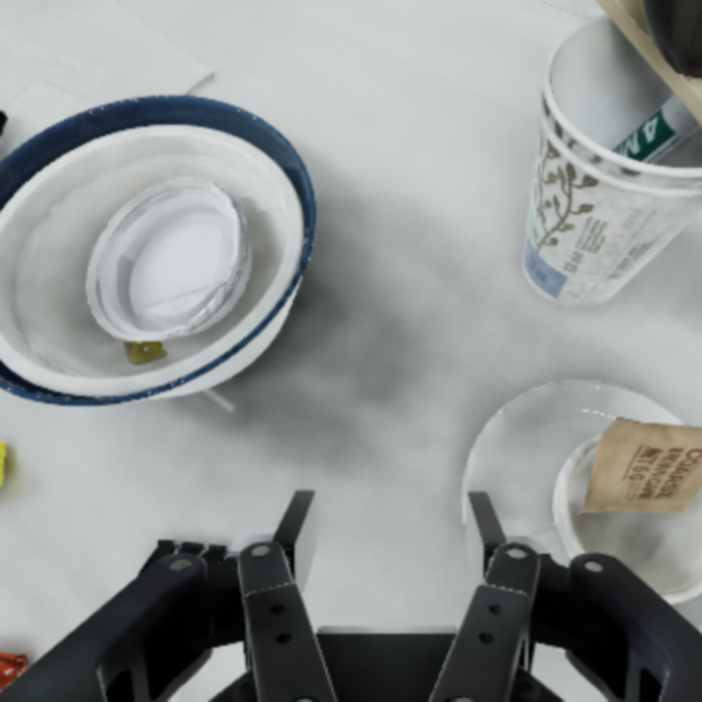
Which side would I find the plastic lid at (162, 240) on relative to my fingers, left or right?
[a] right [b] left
b
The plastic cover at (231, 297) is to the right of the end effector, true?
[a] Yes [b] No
b
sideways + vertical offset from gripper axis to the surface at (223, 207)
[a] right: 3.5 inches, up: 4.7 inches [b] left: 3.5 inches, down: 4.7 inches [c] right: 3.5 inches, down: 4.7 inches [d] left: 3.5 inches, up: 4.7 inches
d
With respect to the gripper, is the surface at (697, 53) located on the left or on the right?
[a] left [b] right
b
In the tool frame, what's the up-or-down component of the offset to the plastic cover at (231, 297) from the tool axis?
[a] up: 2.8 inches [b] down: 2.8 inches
a
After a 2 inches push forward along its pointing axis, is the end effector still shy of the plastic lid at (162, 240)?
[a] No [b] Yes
b
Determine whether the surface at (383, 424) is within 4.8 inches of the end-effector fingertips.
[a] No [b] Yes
b
